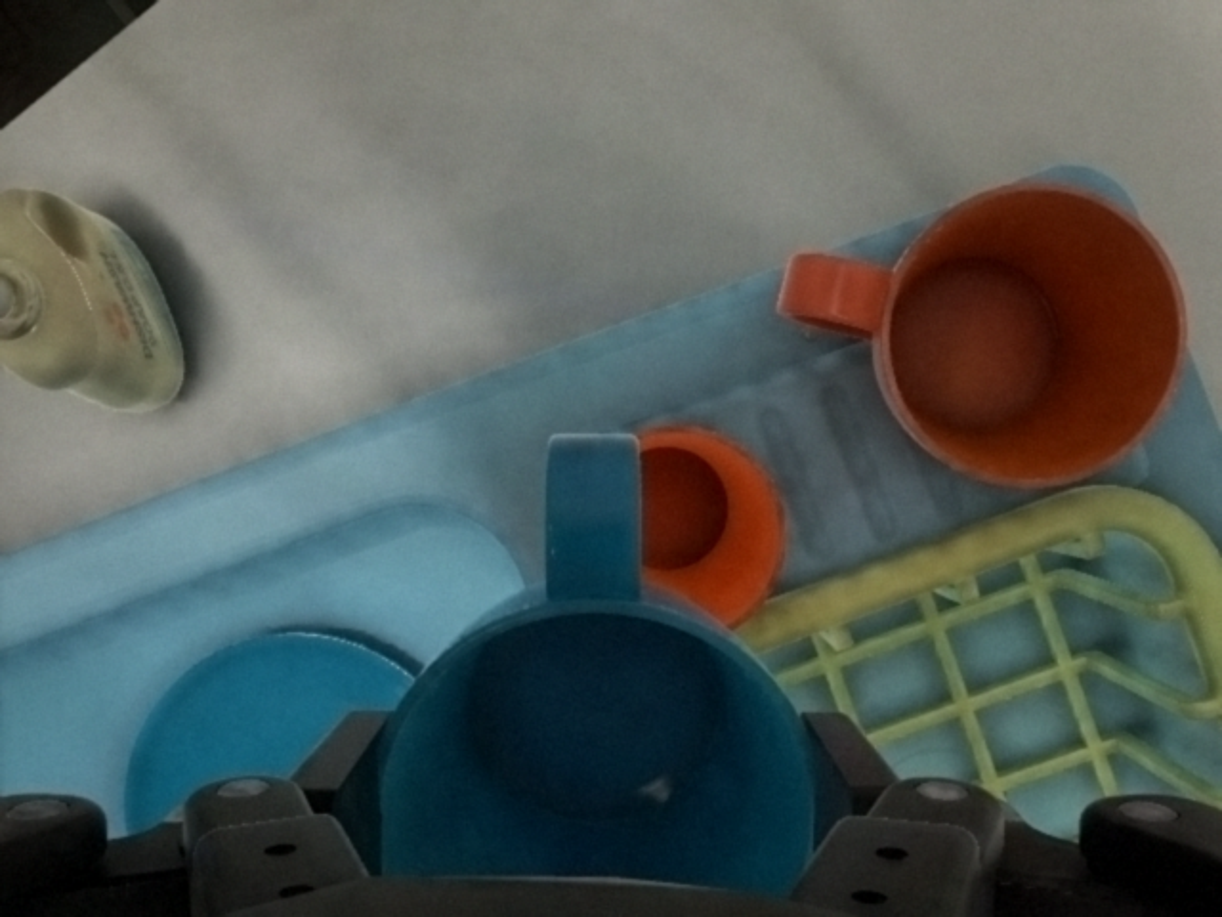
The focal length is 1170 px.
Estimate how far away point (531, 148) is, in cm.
36.7
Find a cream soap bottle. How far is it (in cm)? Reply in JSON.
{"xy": [83, 304], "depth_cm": 30.5}
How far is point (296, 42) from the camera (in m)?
0.366
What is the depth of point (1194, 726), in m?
0.305
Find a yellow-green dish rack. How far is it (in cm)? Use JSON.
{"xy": [1104, 507], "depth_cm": 26.3}
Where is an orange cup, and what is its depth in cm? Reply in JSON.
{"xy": [1011, 369], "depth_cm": 26.5}
